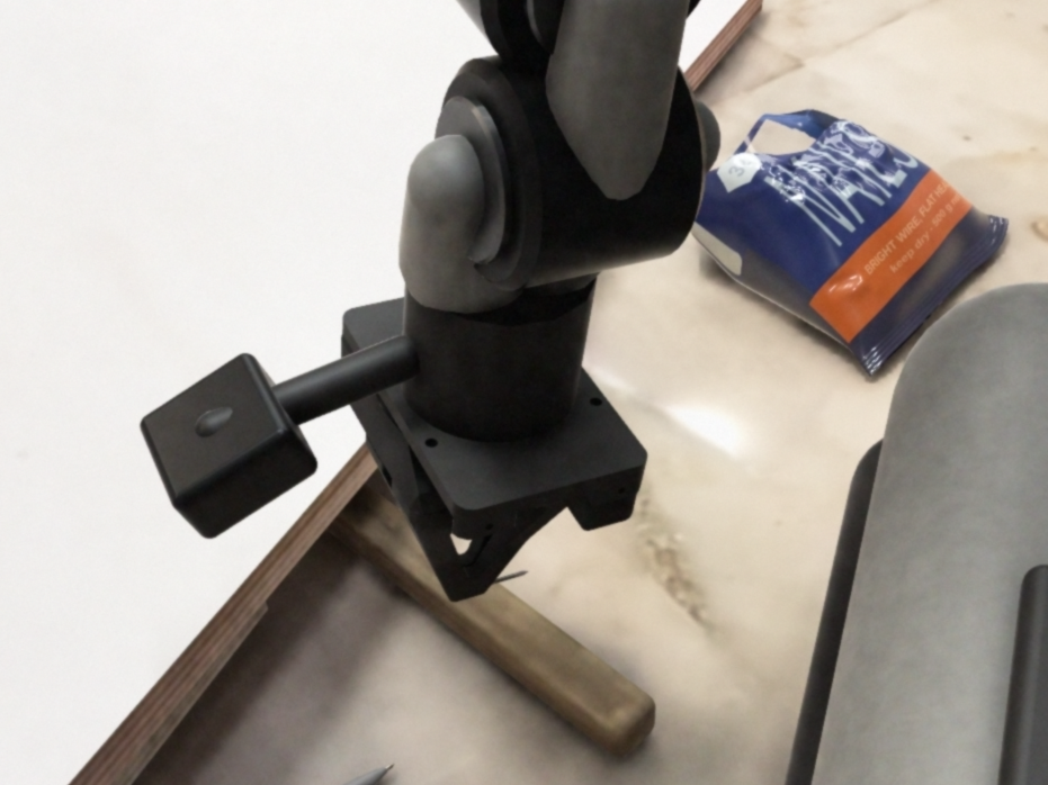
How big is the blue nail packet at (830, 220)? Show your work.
True size ≈ 12.6 cm
Edges: (734, 151), (943, 301)
Size in the image = √((943 − 734)² + (301 − 151)²) = 257 px
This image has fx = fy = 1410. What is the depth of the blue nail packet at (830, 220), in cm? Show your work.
Depth = focal length × true size ÷ size in the image = 1410 × 12.6 ÷ 257 = 69.1 cm
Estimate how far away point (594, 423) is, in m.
0.44
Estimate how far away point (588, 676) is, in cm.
55.5
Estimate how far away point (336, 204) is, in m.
0.71
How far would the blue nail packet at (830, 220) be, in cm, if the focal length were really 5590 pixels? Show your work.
Depth = focal length × true size ÷ size in the image = 5590 × 12.6 ÷ 257 = 274.1 cm
